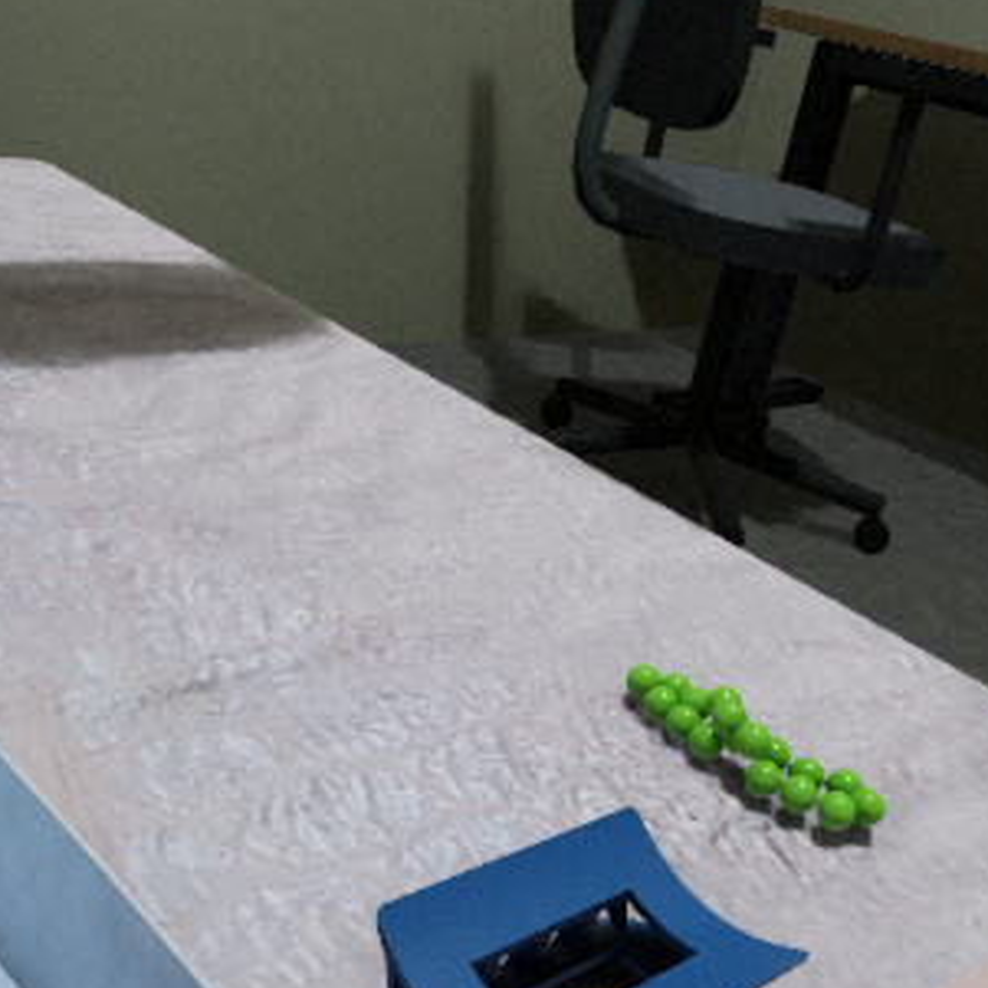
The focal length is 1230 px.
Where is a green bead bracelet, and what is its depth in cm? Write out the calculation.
Pixel: (746, 736)
Opposite edges: (633, 666), (868, 827)
Span in pixels = √((868 - 633)² + (827 - 666)²) = 285 px
Actual span ≈ 7.7 cm
Distance from the camera = focal length × actual span / span in pixels = 1230 × 7.7 / 285 = 33.2 cm
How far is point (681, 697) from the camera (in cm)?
34.0
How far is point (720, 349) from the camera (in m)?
1.842
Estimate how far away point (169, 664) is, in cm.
32.1
